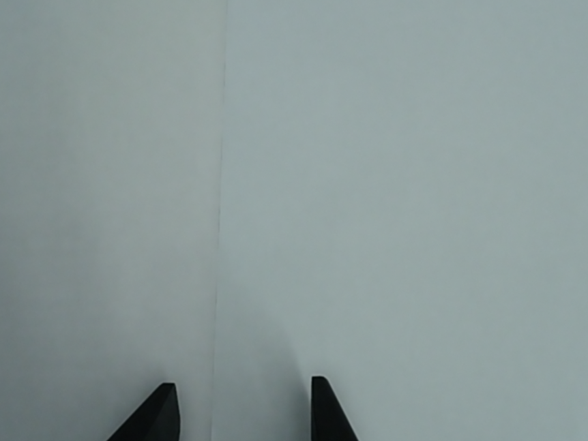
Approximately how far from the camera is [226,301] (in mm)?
151

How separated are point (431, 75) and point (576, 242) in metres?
0.062

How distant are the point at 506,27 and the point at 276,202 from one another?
0.089 m

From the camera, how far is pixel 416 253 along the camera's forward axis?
154 millimetres

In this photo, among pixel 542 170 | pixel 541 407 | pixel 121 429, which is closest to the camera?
pixel 121 429

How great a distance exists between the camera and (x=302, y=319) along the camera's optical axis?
0.490 feet

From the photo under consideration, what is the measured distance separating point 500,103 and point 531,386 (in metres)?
0.079

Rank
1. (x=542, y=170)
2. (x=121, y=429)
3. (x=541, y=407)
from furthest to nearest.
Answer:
(x=542, y=170)
(x=541, y=407)
(x=121, y=429)

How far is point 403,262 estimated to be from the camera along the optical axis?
0.502 ft

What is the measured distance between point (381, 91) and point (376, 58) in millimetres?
11

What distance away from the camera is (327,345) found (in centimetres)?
14.7

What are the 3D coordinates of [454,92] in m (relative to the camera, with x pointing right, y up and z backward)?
(0.047, 0.037, -0.168)

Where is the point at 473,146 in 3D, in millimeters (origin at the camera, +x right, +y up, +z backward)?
(51, 21, -163)

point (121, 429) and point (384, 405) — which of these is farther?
point (384, 405)

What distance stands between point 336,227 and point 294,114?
3.6 cm

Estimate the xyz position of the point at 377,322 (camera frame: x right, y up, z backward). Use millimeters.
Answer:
(21, -26, -149)

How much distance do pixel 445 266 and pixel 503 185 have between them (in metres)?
0.029

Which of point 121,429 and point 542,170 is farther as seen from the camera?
point 542,170

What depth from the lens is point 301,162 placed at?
162 mm

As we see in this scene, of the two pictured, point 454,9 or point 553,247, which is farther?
point 454,9

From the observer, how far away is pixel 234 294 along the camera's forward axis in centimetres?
15.2

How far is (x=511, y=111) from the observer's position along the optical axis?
16.6 centimetres

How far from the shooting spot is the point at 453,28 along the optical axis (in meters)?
0.174
